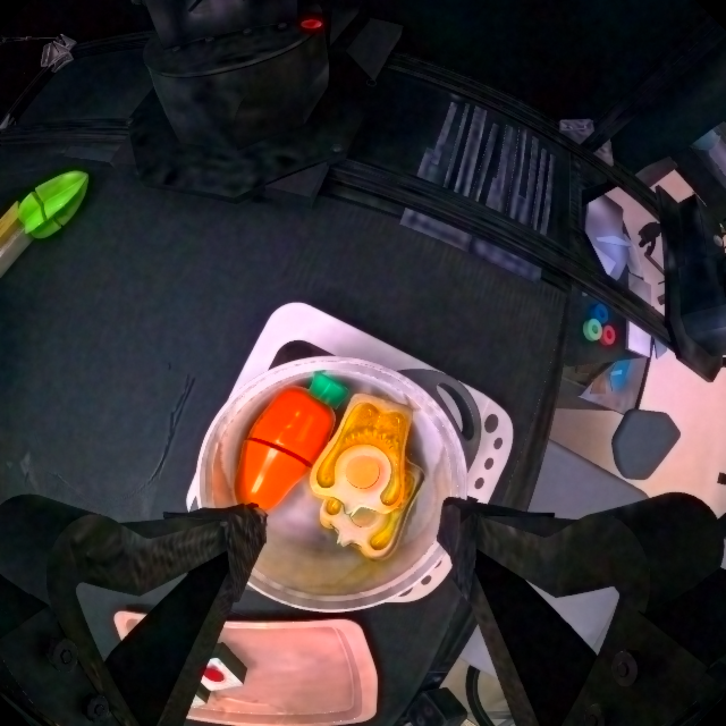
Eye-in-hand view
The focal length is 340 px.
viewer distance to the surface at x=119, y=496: 0.201 m
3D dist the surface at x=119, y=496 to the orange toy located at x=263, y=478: 0.159 m
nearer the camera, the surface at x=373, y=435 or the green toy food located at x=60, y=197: The surface at x=373, y=435
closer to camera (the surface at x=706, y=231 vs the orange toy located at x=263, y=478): The orange toy located at x=263, y=478
